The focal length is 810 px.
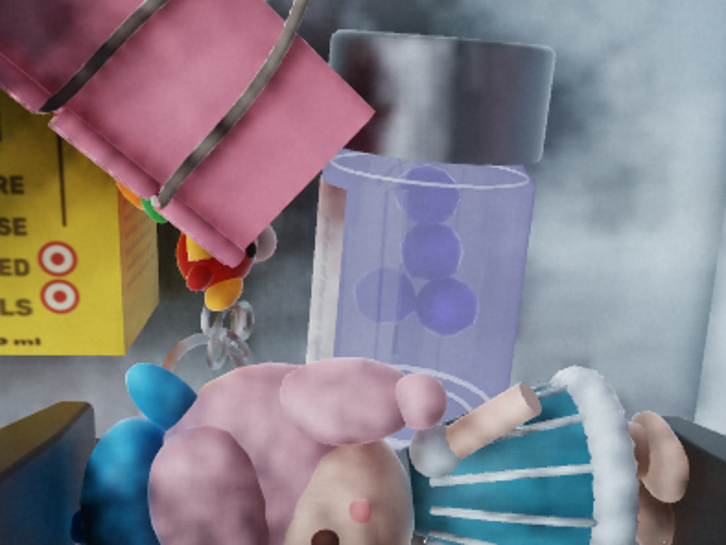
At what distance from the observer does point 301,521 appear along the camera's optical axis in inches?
3.38

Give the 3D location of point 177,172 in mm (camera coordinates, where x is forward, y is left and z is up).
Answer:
(114, 26, 14)

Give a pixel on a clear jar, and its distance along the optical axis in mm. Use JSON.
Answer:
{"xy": [474, 126], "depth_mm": 123}

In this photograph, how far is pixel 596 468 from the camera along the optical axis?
0.091m

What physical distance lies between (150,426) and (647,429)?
5.9 cm

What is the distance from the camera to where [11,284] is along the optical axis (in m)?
0.135

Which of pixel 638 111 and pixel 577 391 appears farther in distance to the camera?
pixel 638 111

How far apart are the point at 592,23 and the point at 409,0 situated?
36 millimetres

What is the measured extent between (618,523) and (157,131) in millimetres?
77

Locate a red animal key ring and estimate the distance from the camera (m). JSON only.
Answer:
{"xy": [203, 271], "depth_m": 0.134}

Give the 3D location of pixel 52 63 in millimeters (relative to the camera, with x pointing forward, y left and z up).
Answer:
(106, 42, 28)

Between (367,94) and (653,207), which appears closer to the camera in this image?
(367,94)

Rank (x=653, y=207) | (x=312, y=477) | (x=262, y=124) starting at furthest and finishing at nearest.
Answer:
(x=653, y=207)
(x=262, y=124)
(x=312, y=477)

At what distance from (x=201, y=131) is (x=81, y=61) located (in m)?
0.019

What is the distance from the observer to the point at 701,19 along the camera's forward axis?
0.157 m

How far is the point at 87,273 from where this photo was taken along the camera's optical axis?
0.135 m

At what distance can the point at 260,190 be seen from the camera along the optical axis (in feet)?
0.396

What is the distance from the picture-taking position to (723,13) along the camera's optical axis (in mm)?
157

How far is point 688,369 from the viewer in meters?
0.177
